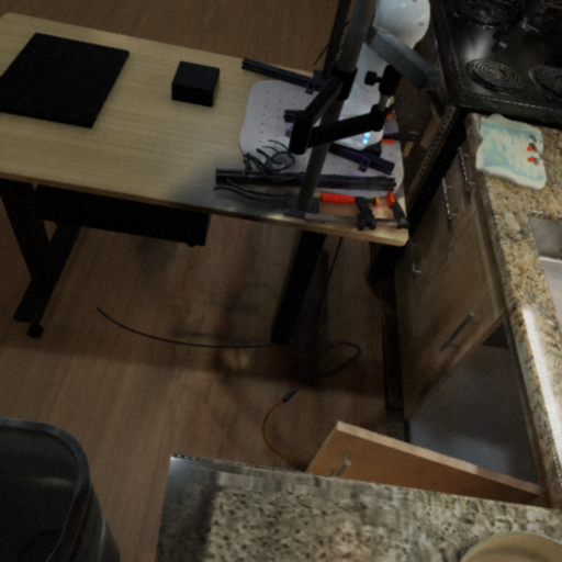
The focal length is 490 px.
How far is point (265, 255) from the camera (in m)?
2.16
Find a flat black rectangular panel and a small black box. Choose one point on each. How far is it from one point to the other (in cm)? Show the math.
Flat black rectangular panel: at (47, 92), depth: about 127.4 cm
Small black box: at (186, 87), depth: about 133.8 cm
Gap across the image: about 34.6 cm
Depth gap = 133.8 - 127.4 = 6.4 cm
Distance = sqrt(gap across the image^2 + depth gap^2) = sqrt(34.6^2 + 6.4^2) = 35.2 cm
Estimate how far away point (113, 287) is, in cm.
194.3
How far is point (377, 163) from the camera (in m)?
1.30
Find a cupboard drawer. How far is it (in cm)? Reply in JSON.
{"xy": [414, 258], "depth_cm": 184.7}
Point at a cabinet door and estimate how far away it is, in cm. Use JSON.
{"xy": [464, 291], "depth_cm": 138.0}
